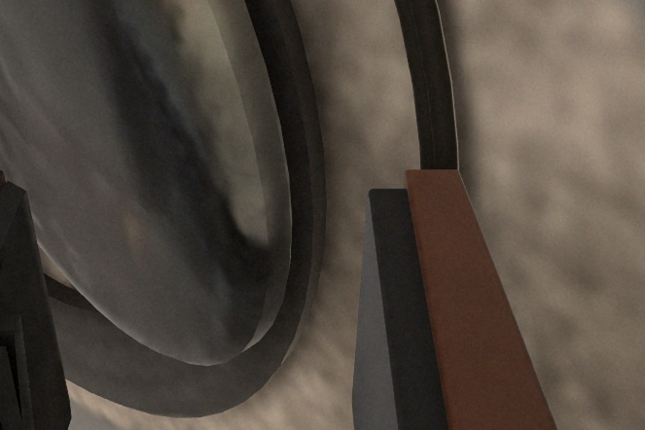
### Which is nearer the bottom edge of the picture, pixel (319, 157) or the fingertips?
the fingertips

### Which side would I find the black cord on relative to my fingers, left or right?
right

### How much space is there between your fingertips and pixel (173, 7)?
about 0.025 metres

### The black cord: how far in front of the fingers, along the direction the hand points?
about 0.016 metres

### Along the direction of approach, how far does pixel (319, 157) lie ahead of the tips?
about 0.029 metres

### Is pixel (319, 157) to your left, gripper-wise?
no

